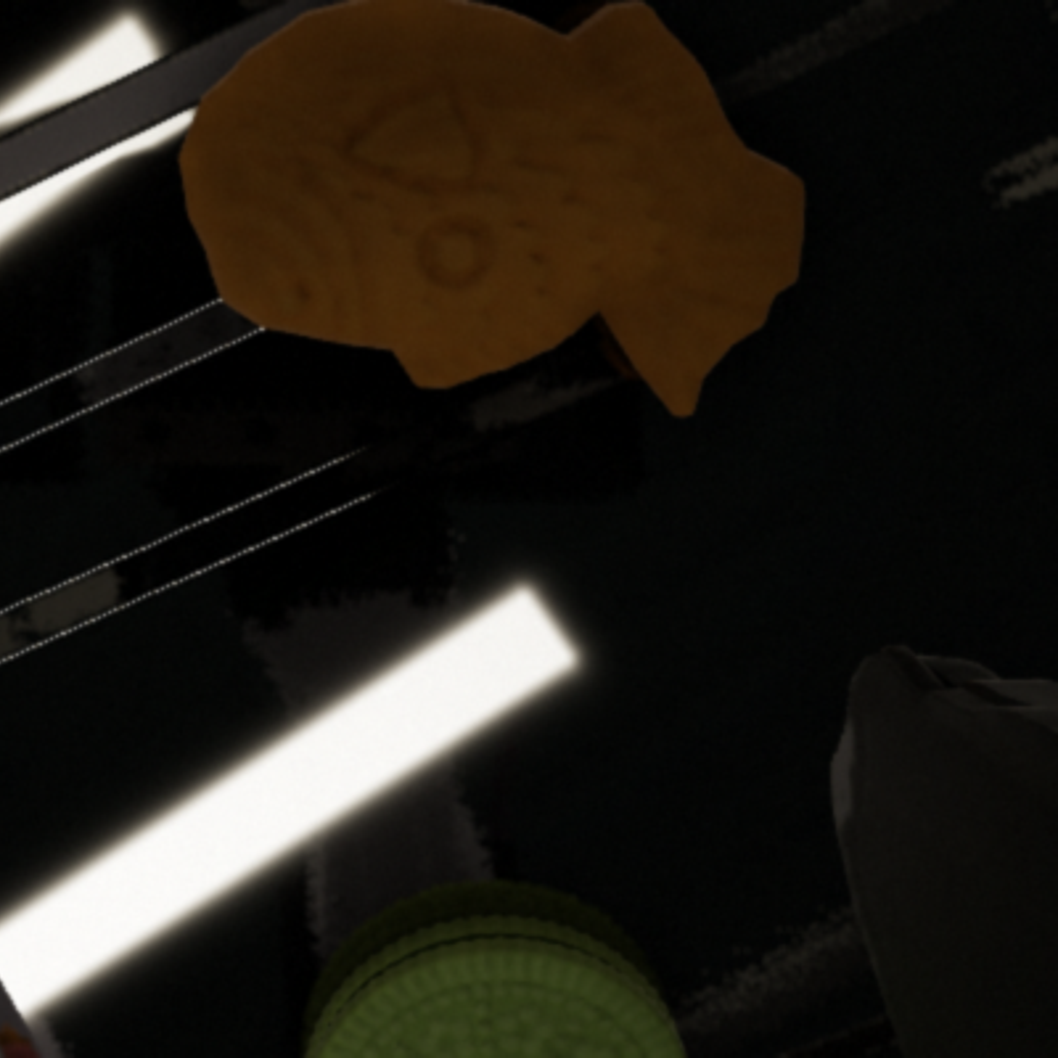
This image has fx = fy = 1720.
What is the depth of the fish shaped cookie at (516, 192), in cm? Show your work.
Actual size ≈ 5.8 cm
Opposite edges: (180, 155), (803, 224)
Size in pixels = √((803 − 180)² + (224 − 155)²) = 627 px
Depth = focal length × actual size / size in pixels = 1720 × 5.8 / 627 = 15.9 cm
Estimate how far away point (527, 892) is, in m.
0.194
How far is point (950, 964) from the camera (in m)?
0.094
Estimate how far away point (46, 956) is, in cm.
19.6
